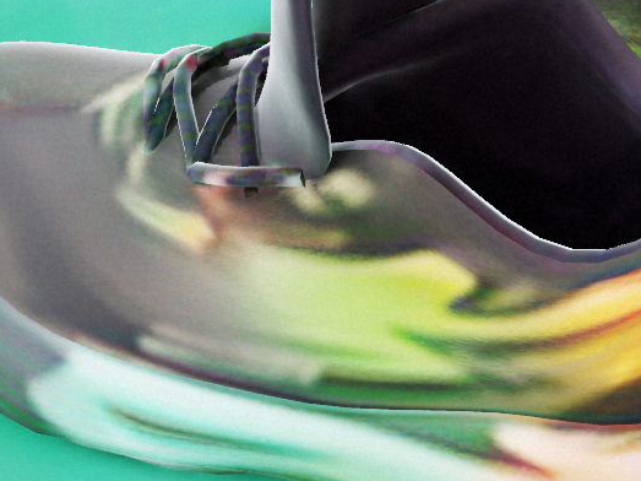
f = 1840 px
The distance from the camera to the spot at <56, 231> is 42 centimeters.
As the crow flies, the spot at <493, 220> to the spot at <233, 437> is 10 centimeters.
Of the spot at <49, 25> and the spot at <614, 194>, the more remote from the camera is the spot at <49, 25>.
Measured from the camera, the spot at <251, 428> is 41 centimeters away.
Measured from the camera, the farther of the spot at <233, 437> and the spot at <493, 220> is the spot at <233, 437>.
